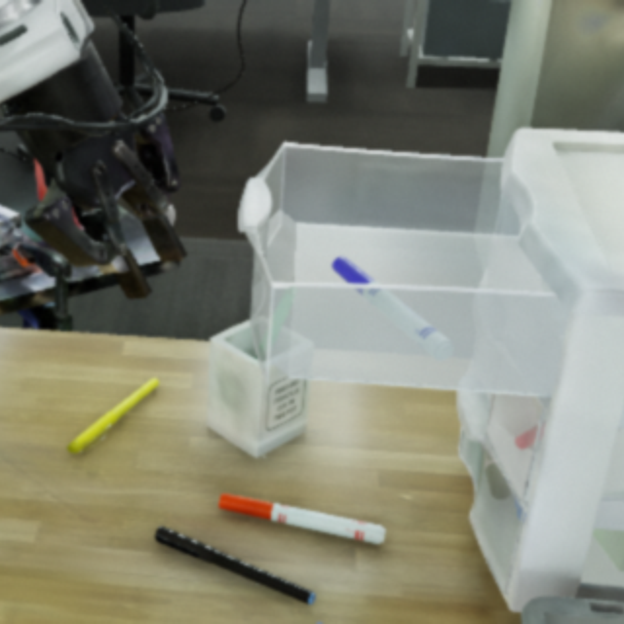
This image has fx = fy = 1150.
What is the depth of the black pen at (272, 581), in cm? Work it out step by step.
True size ≈ 8.7 cm
Edges: (212, 556), (315, 599)
Size in the image = √((315 − 212)² + (599 − 556)²) = 112 px
Depth = focal length × true size ÷ size in the image = 1150 × 8.7 ÷ 112 = 89.3 cm
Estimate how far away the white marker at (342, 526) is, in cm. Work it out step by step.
True size ≈ 9.3 cm
Edges: (271, 510), (384, 536)
Size in the image = √((384 − 271)² + (536 − 510)²) = 116 px
Depth = focal length × true size ÷ size in the image = 1150 × 9.3 ÷ 116 = 92.2 cm
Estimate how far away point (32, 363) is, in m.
1.17
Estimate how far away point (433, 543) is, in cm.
92.9
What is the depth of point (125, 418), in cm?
108.2
